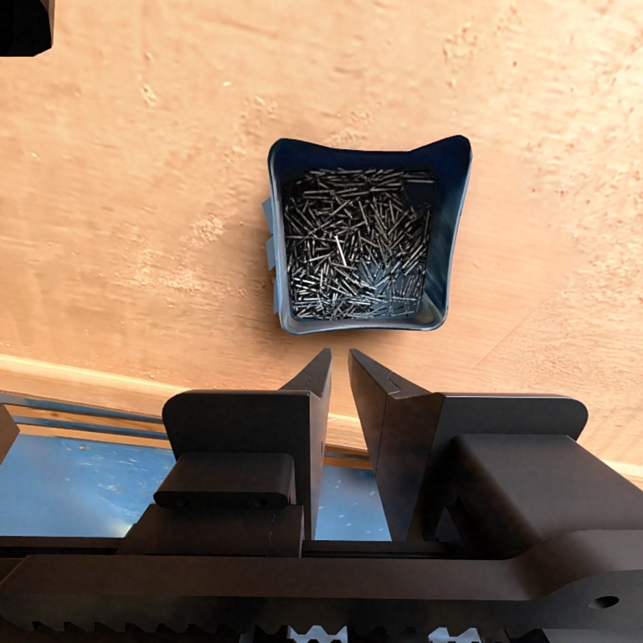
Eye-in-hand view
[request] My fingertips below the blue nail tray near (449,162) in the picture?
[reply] Yes.
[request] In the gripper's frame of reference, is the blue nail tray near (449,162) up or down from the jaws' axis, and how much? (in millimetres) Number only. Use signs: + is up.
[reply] +107
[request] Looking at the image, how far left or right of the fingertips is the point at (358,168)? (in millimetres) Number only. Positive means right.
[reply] +13
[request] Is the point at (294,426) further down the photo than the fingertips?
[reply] Yes.
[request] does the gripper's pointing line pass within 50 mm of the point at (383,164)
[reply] No.
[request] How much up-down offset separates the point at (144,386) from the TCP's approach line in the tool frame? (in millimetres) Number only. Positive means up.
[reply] -56
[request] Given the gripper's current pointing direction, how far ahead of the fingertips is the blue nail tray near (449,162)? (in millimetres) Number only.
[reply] 36
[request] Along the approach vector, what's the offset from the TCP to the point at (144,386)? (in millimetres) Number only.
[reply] 46
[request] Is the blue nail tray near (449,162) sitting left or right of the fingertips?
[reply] right
